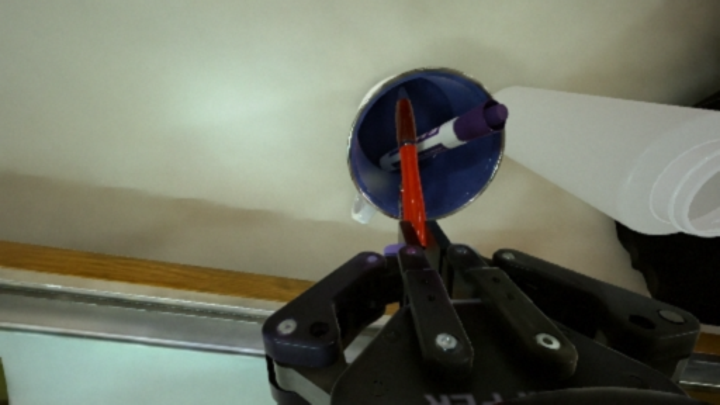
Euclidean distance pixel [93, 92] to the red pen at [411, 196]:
0.277 meters
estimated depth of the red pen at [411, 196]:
0.173 meters
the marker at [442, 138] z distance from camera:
0.179 meters
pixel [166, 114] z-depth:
0.243 meters
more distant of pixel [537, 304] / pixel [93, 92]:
Pixel [93, 92]
